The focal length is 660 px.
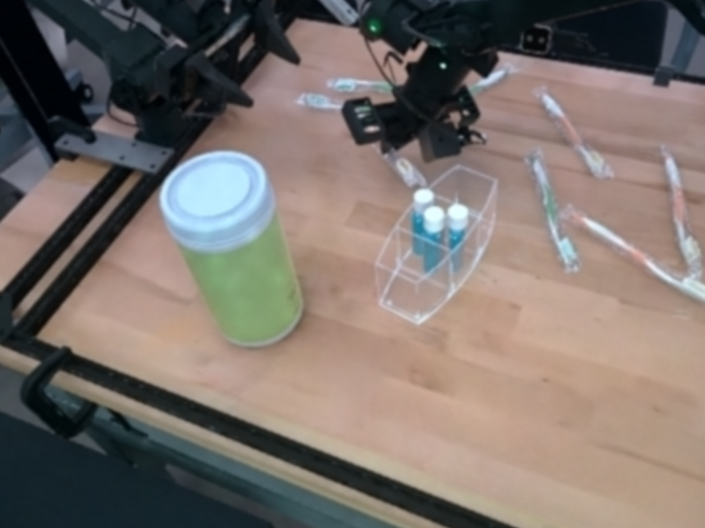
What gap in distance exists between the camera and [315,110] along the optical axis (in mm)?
1020

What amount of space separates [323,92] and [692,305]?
61.5cm

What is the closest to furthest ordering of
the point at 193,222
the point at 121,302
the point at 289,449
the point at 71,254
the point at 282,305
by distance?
1. the point at 193,222
2. the point at 289,449
3. the point at 282,305
4. the point at 121,302
5. the point at 71,254

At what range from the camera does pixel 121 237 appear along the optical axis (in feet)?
2.93

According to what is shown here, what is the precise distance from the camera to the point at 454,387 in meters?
0.70

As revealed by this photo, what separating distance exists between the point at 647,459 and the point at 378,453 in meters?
0.26

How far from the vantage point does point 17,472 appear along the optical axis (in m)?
0.99

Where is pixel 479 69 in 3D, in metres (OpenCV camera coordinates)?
(0.134, -0.205, 0.708)

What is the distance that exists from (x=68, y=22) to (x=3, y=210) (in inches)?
53.62

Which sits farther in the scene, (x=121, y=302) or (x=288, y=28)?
(x=288, y=28)

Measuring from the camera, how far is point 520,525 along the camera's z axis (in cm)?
60.2

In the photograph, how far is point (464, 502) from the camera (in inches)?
24.44

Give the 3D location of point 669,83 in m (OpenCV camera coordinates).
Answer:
(0.459, -0.260, 0.967)

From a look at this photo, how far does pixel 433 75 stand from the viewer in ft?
2.39

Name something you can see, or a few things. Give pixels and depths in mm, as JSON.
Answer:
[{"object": "green toothbrush", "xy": [560, 242], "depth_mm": 789}, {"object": "green canister", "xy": [224, 253], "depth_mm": 623}, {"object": "clear plastic divided holder", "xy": [407, 282], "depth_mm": 702}]

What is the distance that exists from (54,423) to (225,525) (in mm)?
294

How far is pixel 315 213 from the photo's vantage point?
2.900 feet

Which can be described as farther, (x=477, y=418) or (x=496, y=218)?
(x=496, y=218)
